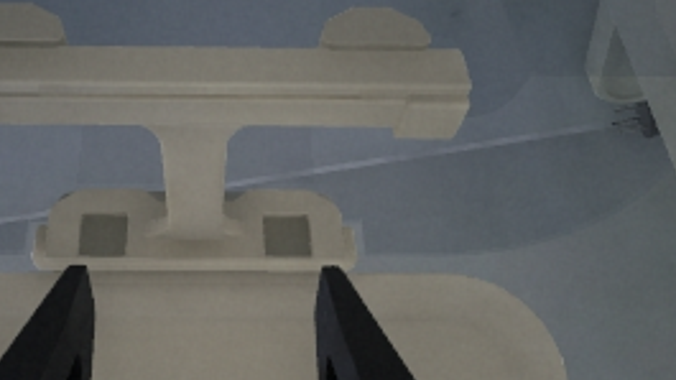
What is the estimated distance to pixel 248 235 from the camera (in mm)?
164

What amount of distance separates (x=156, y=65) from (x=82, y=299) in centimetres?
4.1

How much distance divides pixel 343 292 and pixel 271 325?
0.213 ft

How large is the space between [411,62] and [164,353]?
9.5cm

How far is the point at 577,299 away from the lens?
479mm

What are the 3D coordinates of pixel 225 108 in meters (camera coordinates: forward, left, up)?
(0.115, 0.019, 0.014)

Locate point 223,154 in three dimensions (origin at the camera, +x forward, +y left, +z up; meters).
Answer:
(0.132, 0.022, 0.007)

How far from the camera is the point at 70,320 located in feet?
0.335

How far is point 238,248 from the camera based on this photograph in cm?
16.1

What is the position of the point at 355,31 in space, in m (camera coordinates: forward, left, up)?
(0.121, -0.002, 0.026)

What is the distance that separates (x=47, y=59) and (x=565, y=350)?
41.6cm

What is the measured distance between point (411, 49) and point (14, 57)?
6.6cm

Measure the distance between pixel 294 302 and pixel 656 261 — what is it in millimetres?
375

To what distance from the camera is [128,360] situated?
167mm

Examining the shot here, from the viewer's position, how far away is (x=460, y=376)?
0.182 metres

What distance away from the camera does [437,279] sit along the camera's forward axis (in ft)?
0.590

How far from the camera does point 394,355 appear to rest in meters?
0.100

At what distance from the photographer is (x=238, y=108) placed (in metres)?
0.116
